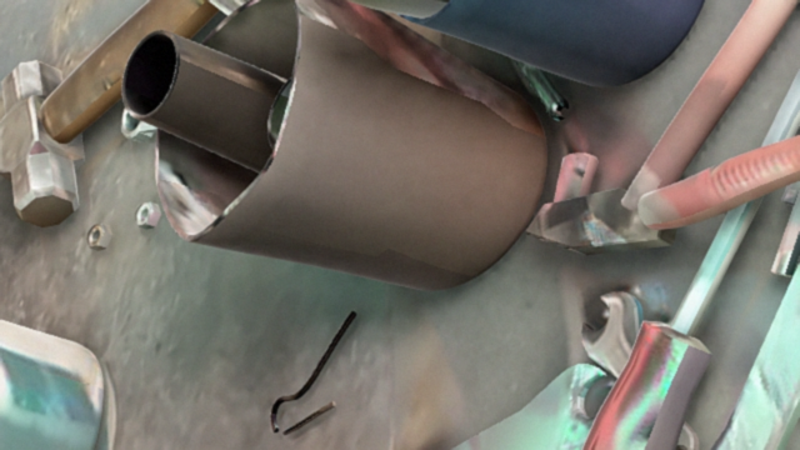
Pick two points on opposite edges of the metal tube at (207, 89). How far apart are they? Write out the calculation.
Real size: about 3.9 cm
Opposite edges: (185, 139), (223, 54)
Size in pixels = sqrt((223 - 185)^2 + (139 - 54)^2) = 93 px
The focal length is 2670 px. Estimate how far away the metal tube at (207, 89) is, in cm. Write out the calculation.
Distance from the camera = focal length * real size / size in pixels = 2670 * 3.9 / 93 = 112.0 cm
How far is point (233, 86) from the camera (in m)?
1.09
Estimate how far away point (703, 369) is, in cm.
101.7
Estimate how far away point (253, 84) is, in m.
1.10
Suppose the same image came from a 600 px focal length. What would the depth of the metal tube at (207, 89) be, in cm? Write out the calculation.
Distance from the camera = focal length * real size / size in pixels = 600 * 3.9 / 93 = 25.2 cm
